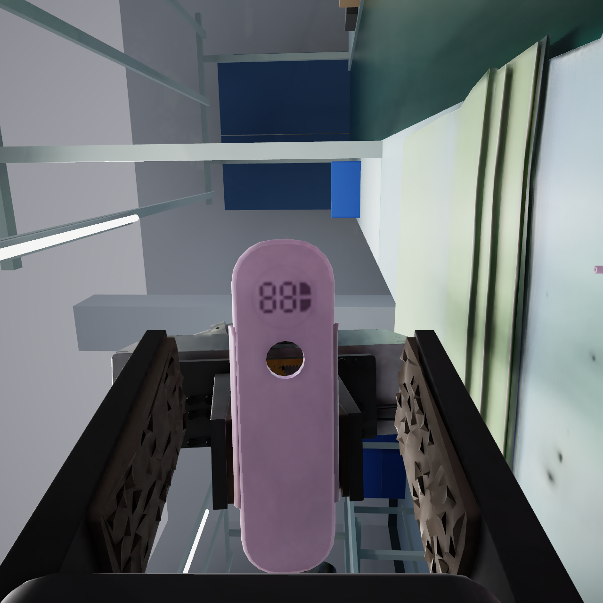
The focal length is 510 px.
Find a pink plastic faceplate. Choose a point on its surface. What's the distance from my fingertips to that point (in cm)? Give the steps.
Where the fingertips would meet: at (291, 382), depth ≈ 11.2 cm
Pink plastic faceplate: at (295, 501), depth ≈ 14.3 cm
Forward = object depth - fingertip depth = 14.3 - 11.2 = 3.1 cm
Right of the fingertips ≈ 0.1 cm
Down from the fingertips ≈ 3.9 cm
Total distance = √(forward² + right² + down²) = √(3.1² + 0.1² + 3.9²) = 5.0 cm
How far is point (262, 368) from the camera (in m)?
0.14
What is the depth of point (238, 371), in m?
0.14
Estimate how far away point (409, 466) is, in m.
0.10
